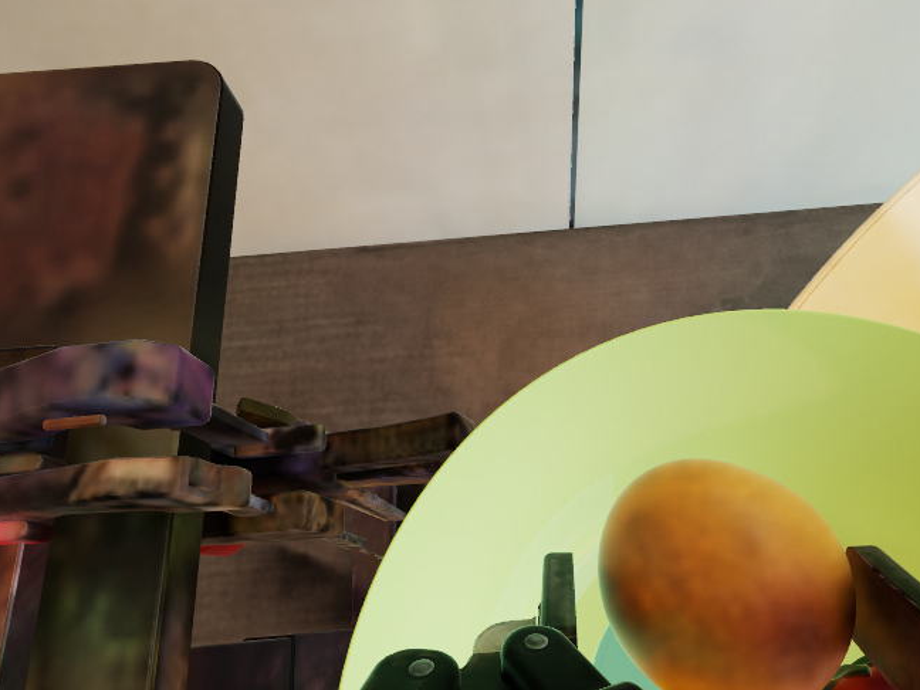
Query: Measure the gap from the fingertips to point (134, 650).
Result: 19 cm
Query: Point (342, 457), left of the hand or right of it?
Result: left
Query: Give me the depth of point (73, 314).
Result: 27 cm
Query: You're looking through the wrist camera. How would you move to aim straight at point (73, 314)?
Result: 23 cm left / 6 cm up
